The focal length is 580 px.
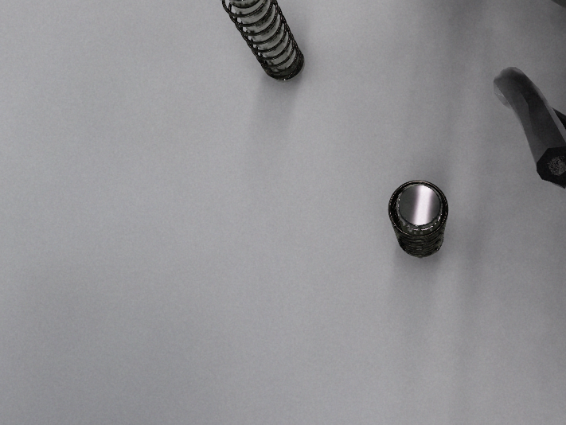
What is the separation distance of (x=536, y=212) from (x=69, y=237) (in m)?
0.18

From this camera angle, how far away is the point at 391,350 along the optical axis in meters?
0.20

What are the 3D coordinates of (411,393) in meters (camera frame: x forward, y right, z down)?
(0.197, 0.044, 0.061)

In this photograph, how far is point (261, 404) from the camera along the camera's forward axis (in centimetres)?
20.9

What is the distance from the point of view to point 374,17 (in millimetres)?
225

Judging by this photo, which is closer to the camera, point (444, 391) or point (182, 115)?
point (444, 391)

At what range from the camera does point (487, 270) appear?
198mm

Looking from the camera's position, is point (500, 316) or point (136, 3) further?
point (136, 3)

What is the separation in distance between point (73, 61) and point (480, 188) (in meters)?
0.18

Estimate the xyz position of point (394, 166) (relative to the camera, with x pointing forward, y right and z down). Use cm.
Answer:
(21.2, 4.1, -1.7)

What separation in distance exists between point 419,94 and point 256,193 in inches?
2.83

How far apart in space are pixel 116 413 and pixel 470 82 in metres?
0.18

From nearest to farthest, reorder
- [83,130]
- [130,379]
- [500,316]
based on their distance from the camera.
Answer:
[500,316] → [130,379] → [83,130]

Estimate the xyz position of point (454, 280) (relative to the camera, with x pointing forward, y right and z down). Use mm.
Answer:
(200, 60, 24)

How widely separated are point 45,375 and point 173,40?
0.14 m

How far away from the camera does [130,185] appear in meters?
0.24

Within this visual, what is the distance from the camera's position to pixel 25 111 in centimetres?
25.5

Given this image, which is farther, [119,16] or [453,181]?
[119,16]

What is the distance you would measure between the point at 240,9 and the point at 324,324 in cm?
11.0

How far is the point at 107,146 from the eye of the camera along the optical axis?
0.794 feet

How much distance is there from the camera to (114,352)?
0.739 feet

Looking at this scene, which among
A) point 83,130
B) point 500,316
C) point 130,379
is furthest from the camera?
point 83,130

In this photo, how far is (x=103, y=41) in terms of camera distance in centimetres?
25.2
